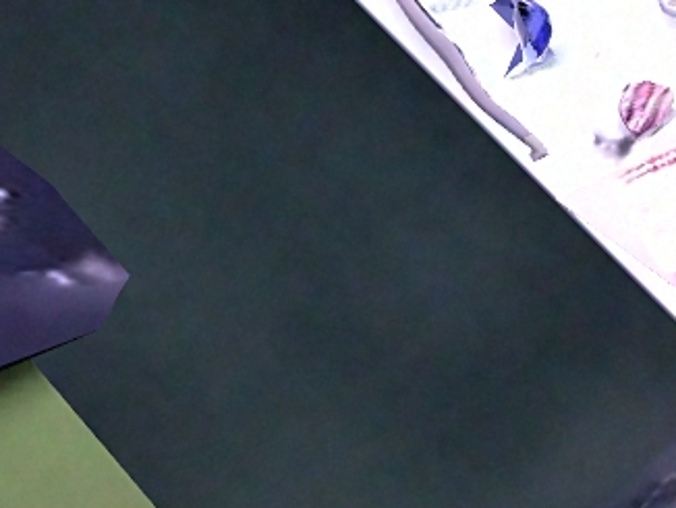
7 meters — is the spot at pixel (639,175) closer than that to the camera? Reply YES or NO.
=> YES
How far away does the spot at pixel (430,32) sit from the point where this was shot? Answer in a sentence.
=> From the look of it, the spot at pixel (430,32) is 4.47 meters from the camera.
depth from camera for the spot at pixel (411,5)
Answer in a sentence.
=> The spot at pixel (411,5) sits 4.50 meters from the camera.
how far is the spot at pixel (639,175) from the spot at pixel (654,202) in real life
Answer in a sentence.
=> Going straight from the spot at pixel (654,202) to the spot at pixel (639,175) covers 0.05 meters.
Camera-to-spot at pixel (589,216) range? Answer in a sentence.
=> In this image, the depth of the spot at pixel (589,216) is roughly 4.34 meters.
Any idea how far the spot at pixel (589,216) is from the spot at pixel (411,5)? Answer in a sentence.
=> The 3D distance between the spot at pixel (589,216) and the spot at pixel (411,5) comes to 0.43 meters.
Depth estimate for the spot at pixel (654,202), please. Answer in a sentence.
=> The spot at pixel (654,202) is at a depth of 4.33 meters.
